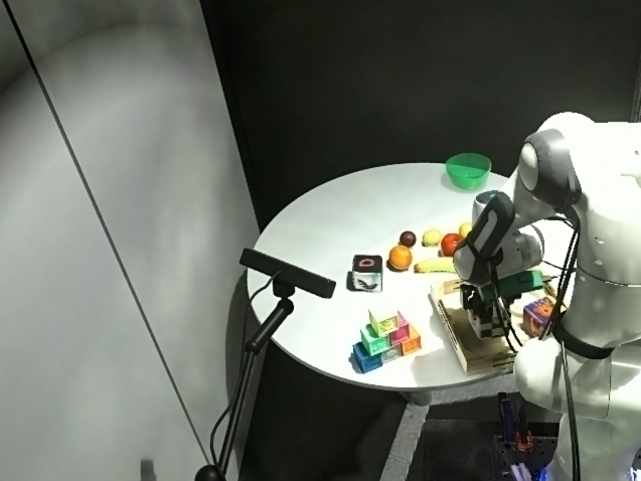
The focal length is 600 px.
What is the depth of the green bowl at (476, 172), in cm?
210.0
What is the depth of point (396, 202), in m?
2.040
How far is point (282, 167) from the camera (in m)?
2.515
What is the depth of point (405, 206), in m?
2.014
